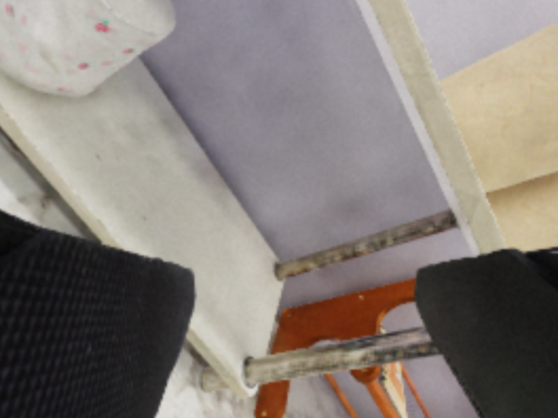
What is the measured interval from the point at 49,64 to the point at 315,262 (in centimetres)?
38.9

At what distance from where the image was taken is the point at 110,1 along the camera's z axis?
0.670 feet

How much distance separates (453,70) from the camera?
0.341 metres

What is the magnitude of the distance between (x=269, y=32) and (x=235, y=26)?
43mm

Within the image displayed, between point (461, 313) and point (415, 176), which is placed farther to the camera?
point (415, 176)

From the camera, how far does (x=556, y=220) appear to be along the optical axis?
253 mm

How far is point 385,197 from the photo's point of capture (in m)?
0.454

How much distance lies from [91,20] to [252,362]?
366 millimetres

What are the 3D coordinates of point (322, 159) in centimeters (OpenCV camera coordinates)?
(6.1, -7.8, 43.9)

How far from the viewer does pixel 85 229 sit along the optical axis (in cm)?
33.8

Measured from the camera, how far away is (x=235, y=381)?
0.372m

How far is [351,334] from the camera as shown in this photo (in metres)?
0.496

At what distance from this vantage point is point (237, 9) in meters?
0.346

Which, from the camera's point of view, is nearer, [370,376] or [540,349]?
[540,349]

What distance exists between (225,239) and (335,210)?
17.1 centimetres

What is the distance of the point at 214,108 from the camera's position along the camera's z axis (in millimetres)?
427

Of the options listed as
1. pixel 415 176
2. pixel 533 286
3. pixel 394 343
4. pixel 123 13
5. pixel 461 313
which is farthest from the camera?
pixel 415 176

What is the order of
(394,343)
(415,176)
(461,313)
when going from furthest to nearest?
(415,176)
(394,343)
(461,313)

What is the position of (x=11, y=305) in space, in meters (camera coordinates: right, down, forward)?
(-0.025, 0.008, 0.032)

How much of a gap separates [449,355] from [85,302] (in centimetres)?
7.8

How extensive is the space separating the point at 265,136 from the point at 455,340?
389mm

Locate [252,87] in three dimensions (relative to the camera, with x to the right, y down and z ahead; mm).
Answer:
(-35, -168, 398)
